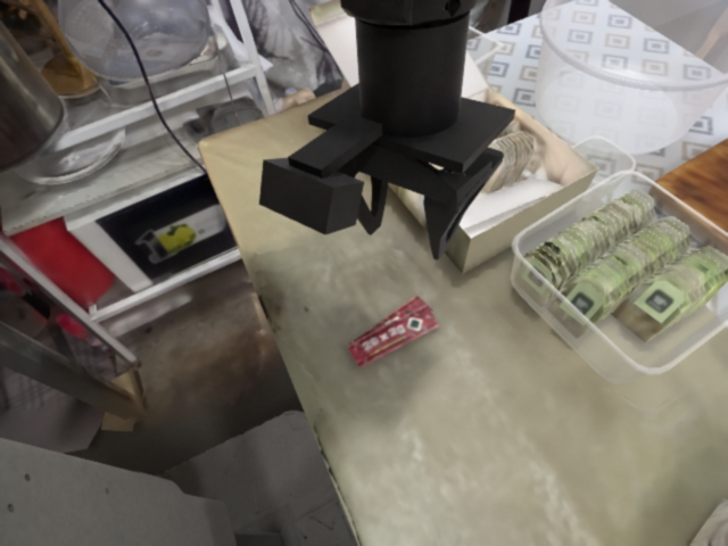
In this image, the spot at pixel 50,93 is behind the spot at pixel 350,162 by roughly 47 cm.
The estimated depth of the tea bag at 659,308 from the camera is 38 cm.
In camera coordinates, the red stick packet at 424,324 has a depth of 42 cm.
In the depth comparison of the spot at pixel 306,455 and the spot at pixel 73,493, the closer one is the spot at pixel 73,493.
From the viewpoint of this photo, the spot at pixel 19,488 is 23 cm away.
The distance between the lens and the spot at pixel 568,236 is 40 cm.
